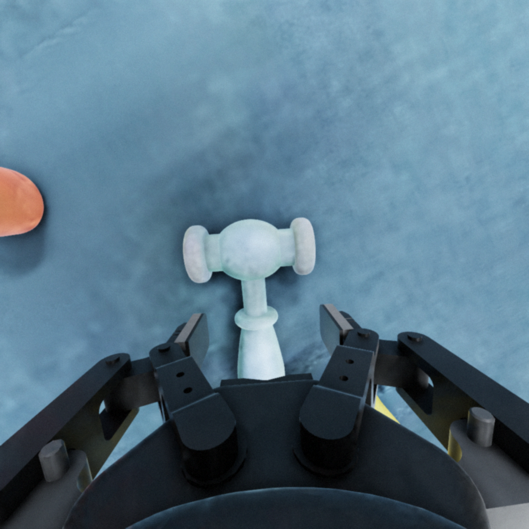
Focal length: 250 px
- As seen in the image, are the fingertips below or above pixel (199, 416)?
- Above
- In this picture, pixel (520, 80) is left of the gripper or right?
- Right
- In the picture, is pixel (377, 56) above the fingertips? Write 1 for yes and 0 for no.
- 1
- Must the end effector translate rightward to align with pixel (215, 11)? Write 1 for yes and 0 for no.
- 0
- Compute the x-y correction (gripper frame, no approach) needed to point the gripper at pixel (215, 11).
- Left: 1 in / up: 7 in
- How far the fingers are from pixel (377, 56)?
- 7 in
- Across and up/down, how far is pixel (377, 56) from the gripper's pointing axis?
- Right: 3 in / up: 6 in
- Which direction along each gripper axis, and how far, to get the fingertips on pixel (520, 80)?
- Right: 6 in / up: 6 in / forward: 1 in
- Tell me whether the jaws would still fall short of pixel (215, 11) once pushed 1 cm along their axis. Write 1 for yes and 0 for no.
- 1
